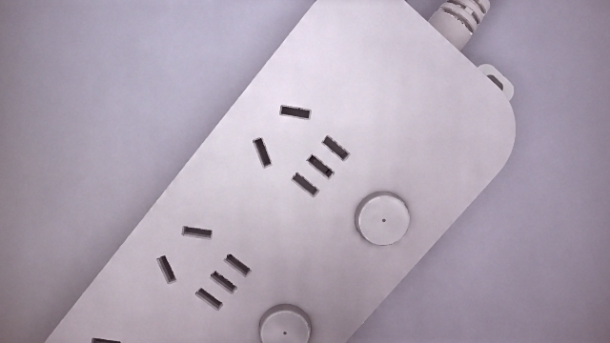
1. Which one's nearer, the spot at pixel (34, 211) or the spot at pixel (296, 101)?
The spot at pixel (296, 101)
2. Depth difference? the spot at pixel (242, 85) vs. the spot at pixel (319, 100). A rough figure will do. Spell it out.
Three centimetres
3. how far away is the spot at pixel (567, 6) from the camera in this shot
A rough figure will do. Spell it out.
Thirteen centimetres
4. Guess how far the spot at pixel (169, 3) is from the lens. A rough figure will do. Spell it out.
Thirteen centimetres
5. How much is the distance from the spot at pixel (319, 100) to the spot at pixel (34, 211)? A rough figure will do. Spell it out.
Eleven centimetres
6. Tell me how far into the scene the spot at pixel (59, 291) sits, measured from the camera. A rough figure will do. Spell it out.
Fourteen centimetres
